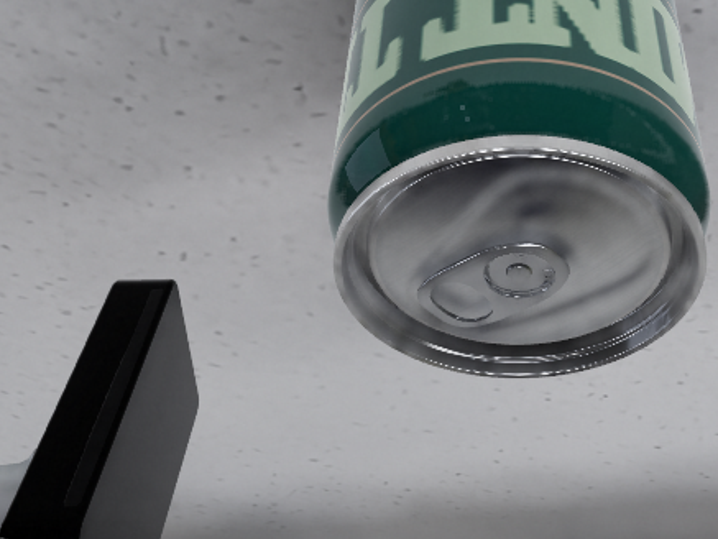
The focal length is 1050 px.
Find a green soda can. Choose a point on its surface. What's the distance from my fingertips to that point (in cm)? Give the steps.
Where the fingertips would meet: pixel (503, 285), depth ≈ 13.8 cm
Green soda can: pixel (449, 209), depth ≈ 14.5 cm
Forward = object depth − fingertip depth = 14.5 − 13.8 = 0.7 cm
Right of the fingertips ≈ -0.7 cm
Down from the fingertips ≈ -1.0 cm
Distance = √(forward² + right² + down²) = √(0.7² + (-0.7)² + (-1.0)²) = 1.4 cm
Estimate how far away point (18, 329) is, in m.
0.346
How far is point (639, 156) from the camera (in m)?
0.140
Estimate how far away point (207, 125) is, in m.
0.276
